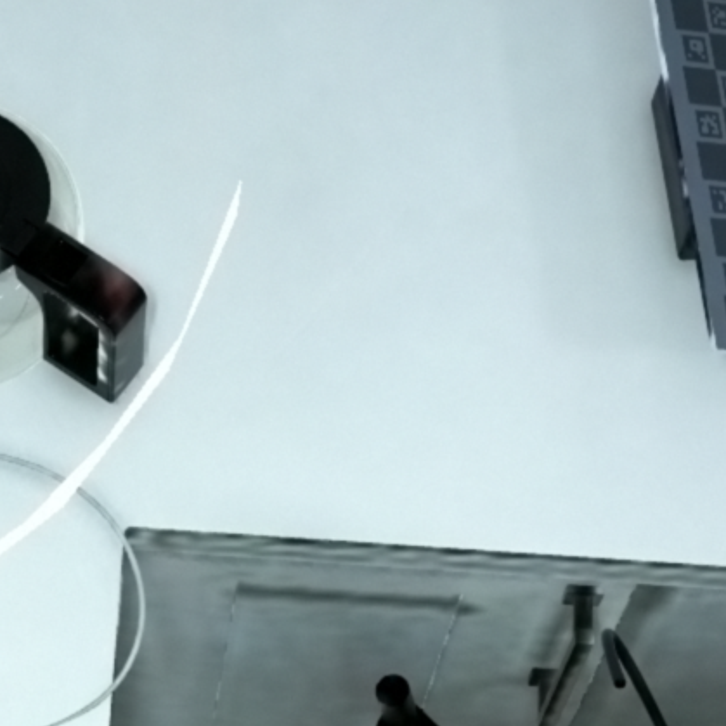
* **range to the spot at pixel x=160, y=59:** 1.8 meters.
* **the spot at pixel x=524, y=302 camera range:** 1.8 meters.
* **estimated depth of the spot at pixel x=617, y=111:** 1.8 meters.
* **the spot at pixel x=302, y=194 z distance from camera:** 1.8 meters.
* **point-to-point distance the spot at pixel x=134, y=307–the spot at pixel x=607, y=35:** 0.3 meters.
